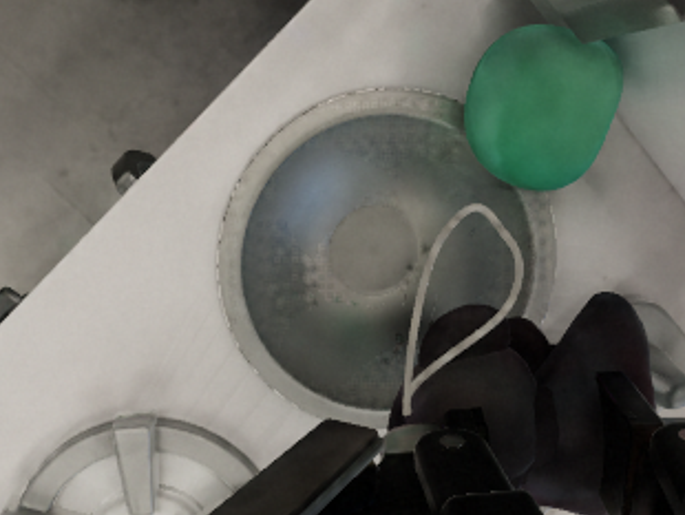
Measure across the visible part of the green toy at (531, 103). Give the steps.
Physical span: about 5.9 cm
Edges: (470, 82), (607, 130)
Span in pixels = sqrt((607 - 470)^2 + (130 - 82)^2) = 145 px
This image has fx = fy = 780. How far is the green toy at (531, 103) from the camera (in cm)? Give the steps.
Distance = focal length * physical span / span in pixels = 780 * 5.9 / 145 = 31.7 cm
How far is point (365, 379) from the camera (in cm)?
40.9
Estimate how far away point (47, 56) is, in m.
0.73
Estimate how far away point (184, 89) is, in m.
0.75
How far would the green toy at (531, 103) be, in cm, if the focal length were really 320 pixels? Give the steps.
Distance = focal length * physical span / span in pixels = 320 * 5.9 / 145 = 13.0 cm
